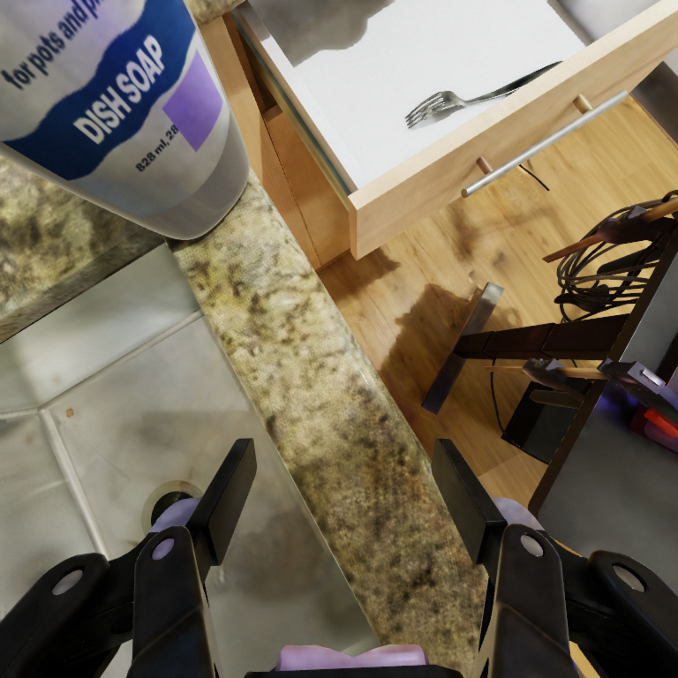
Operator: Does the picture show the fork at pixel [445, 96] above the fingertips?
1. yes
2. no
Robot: 1.
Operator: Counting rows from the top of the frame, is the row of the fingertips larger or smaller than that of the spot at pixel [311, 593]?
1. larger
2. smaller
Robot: 2.
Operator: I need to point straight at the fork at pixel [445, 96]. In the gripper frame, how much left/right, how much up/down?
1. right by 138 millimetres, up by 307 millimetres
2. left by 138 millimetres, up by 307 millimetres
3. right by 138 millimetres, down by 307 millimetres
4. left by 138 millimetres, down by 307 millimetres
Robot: 1.
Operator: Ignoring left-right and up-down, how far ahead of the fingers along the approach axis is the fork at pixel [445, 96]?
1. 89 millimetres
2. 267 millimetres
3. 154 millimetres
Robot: 2.
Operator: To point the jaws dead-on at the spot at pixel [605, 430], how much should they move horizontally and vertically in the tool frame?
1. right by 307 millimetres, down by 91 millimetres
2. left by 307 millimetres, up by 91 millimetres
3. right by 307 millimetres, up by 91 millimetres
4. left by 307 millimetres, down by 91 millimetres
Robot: 1.
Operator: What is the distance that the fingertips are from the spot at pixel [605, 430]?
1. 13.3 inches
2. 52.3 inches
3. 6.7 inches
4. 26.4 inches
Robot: 1.
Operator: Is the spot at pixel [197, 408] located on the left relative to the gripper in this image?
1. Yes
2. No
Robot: 1.
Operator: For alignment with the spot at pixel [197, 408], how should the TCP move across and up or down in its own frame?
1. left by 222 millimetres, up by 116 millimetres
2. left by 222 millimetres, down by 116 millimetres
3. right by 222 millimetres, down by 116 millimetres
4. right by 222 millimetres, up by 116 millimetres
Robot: 2.
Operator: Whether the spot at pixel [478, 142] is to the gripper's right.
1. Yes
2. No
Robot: 1.
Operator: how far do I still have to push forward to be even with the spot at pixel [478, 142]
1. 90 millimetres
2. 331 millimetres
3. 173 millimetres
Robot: 3.
